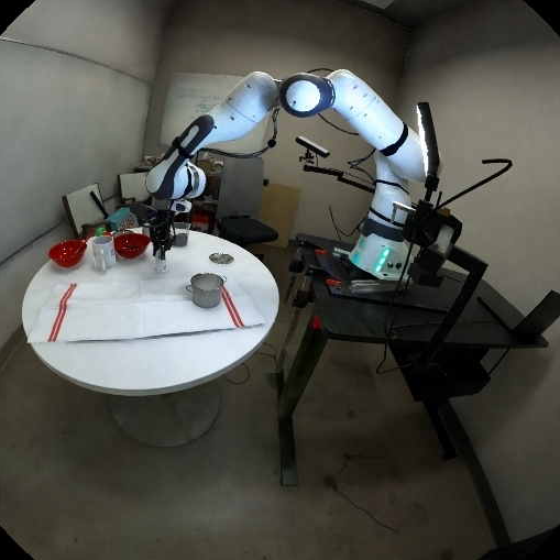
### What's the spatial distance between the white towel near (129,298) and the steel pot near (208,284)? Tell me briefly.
It's about 24.9 centimeters.

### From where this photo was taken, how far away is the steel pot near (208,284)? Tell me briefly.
That's 77.0 centimeters.

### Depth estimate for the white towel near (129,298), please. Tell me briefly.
Its depth is about 65.5 centimeters.

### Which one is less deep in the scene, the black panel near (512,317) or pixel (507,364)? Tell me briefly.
Going with the black panel near (512,317).

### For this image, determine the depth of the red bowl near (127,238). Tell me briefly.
Somewhere near 89.6 centimeters.

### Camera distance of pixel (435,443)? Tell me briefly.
The depth is 112.6 centimeters.

